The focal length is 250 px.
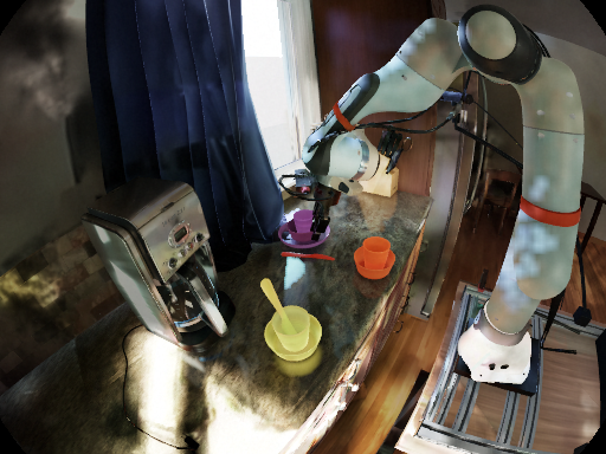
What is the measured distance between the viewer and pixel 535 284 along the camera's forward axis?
0.228m

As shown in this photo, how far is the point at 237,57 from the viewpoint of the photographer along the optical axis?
0.650 meters

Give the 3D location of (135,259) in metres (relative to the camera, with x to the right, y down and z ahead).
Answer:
(-0.282, 0.055, 0.348)

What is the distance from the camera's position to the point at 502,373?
1.226ft

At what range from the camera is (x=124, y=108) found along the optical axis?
467 millimetres

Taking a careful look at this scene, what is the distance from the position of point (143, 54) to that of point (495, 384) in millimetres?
1217

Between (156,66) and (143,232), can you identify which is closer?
(143,232)

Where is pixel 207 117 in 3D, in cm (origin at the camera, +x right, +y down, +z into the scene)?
(-29.1, -33.5, 66.6)

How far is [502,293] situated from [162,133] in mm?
893

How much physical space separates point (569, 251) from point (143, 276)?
0.671 metres

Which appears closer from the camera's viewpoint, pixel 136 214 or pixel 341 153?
pixel 136 214

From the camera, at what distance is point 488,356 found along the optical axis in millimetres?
373

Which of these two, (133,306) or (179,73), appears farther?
(179,73)

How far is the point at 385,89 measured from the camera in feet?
1.162

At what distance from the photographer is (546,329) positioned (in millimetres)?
364

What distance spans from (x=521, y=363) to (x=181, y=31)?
119.6 centimetres

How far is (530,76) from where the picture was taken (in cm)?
17.5
